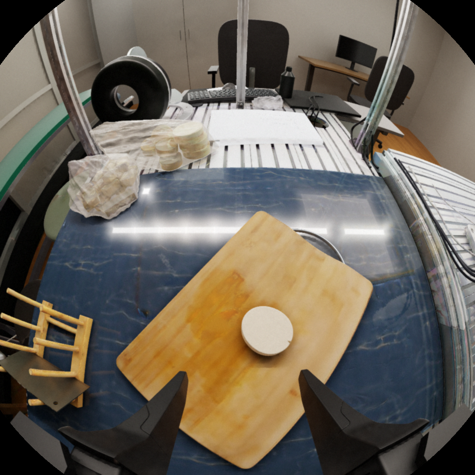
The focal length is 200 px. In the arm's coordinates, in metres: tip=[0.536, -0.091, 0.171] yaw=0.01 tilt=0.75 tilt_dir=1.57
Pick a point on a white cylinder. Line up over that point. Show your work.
White cylinder: at (256, 325)
Going straight down, the gripper lands at: (239, 363)
Gap right in the image ≈ 0.020 m
Gap up in the image ≈ 0.047 m
Image right, in the arm's axes = (cos(yaw), sin(yaw)) = (cos(0.01), sin(0.01)) = (1.000, 0.010)
Image up, in the arm's axes = (-sin(yaw), cos(yaw)) = (-0.010, 1.000)
Move = gap right · image right + gap up · image up = 0.020 · (1.000, 0.010) + 0.047 · (-0.010, 1.000) = (0.020, 0.047) m
New position = tip + move = (0.536, -0.091) + (0.020, 0.047) = (0.556, -0.044) m
Length of the move = √(0.020² + 0.047²) = 0.051 m
Lined up before moving (within 0.02 m)? 0.051 ≥ 0.02, so no
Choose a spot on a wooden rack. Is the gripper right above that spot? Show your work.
Wooden rack: at (76, 372)
Going straight down, the gripper lands at: (239, 363)
Gap right in the image ≈ -0.245 m
Gap up in the image ≈ -0.058 m
Image right, in the arm's axes = (cos(yaw), sin(yaw)) = (cos(0.01), sin(0.01)) = (1.000, 0.010)
Image up, in the arm's axes = (-sin(yaw), cos(yaw)) = (-0.010, 1.000)
Move = gap right · image right + gap up · image up = -0.245 · (1.000, 0.010) + (-0.058) · (-0.010, 1.000) = (-0.244, -0.060) m
New position = tip + move = (0.536, -0.091) + (-0.244, -0.060) = (0.292, -0.151) m
Length of the move = √((-0.244)² + (-0.060)²) = 0.251 m
Lined up (within 0.02 m)? 0.251 ≥ 0.02, so no
